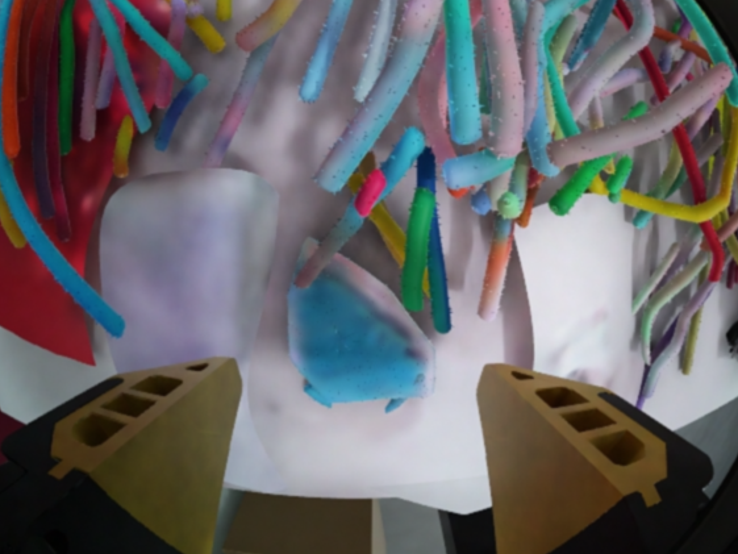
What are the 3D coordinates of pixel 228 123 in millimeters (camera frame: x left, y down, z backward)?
(41, -45, -82)

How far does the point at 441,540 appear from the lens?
1.096 metres

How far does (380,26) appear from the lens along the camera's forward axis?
0.067 m

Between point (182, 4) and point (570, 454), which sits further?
point (182, 4)

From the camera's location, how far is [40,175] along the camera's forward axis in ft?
0.213

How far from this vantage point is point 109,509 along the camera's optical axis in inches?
1.25

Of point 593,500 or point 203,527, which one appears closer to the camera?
point 593,500

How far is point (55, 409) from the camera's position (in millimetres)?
42

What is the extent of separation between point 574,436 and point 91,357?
0.189 metres

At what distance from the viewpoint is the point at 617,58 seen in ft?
0.190

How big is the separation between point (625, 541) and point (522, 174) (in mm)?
79

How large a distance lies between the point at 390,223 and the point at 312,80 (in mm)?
50

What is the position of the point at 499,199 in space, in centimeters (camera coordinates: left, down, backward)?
(-3.0, -1.8, -6.9)

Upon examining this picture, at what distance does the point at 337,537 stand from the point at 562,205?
95.0 cm

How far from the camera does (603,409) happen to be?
55 millimetres

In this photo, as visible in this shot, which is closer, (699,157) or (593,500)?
(593,500)

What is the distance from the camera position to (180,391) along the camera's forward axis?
0.207 feet
